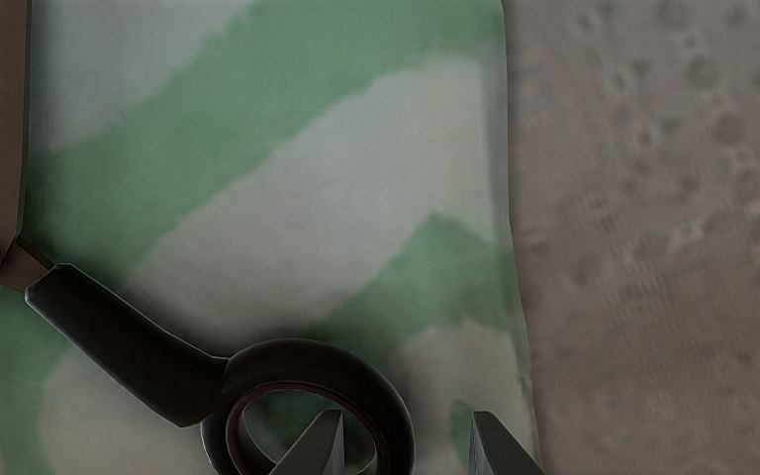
- From the wrist camera, does the surface at column 281, row 212 show up left or right of the gripper?
= left
- From the wrist camera, does the surface at column 587, row 168 show up left or right of the gripper?
= right
- Tell me how the hand must move, in its own frame, to be at the surface at column 353, row 451. (Unit: cm) Leave out the unit. Use signs: + is right and down and forward.
= [-0.9, 1.1, 0.9]
- how far forward along the gripper's axis is the surface at column 587, row 168 relative to the finger tips
(Unit: cm) Leave out the unit.
= 1.0
